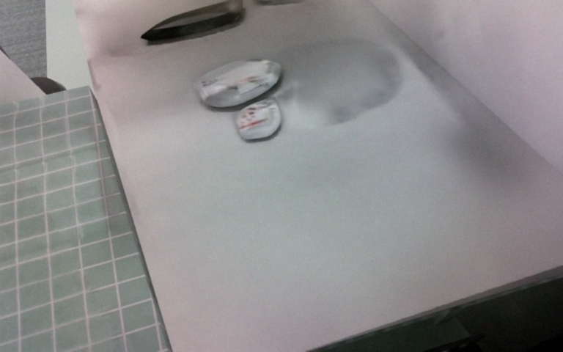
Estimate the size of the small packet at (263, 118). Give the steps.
Real size ≈ 8.4 cm
Edges: (237, 127), (280, 113)
Size in the image = √((280 - 237)² + (127 - 113)²) = 45 px
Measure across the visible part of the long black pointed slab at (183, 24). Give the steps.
Real size ≈ 22.5 cm
Edges: (140, 36), (242, 8)
Size in the image = √((242 - 140)² + (36 - 8)²) = 106 px
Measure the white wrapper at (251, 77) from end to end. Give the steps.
Real size ≈ 17.3 cm
Edges: (199, 97), (280, 66)
Size in the image = √((280 - 199)² + (97 - 66)²) = 87 px
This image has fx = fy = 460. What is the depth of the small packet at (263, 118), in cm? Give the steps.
Depth = focal length · real size / size in the image = 460 · 8.4 / 45 = 85.9 cm
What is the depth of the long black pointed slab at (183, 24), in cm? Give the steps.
Depth = focal length · real size / size in the image = 460 · 22.5 / 106 = 97.6 cm
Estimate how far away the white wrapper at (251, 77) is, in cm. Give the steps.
Depth = focal length · real size / size in the image = 460 · 17.3 / 87 = 91.5 cm
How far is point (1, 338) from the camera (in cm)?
65.1
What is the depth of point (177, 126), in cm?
85.4
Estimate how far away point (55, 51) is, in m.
2.010
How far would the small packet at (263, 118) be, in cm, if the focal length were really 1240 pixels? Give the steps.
Depth = focal length · real size / size in the image = 1240 · 8.4 / 45 = 231.5 cm
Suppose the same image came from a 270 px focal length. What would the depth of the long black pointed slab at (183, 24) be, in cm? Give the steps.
Depth = focal length · real size / size in the image = 270 · 22.5 / 106 = 57.3 cm
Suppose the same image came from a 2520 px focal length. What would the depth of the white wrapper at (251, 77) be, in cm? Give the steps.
Depth = focal length · real size / size in the image = 2520 · 17.3 / 87 = 501.1 cm
